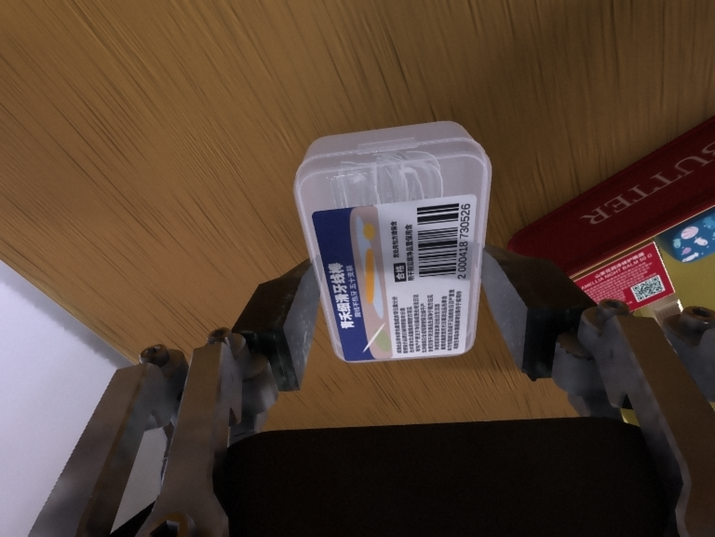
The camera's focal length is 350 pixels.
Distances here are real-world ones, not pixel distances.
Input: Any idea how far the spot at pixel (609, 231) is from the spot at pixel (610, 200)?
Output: approx. 0.024 m
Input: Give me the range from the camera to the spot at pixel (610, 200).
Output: approx. 0.193 m
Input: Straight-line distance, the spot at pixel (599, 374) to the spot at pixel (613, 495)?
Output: approx. 0.036 m
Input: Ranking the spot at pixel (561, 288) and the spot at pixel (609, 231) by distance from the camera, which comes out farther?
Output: the spot at pixel (609, 231)
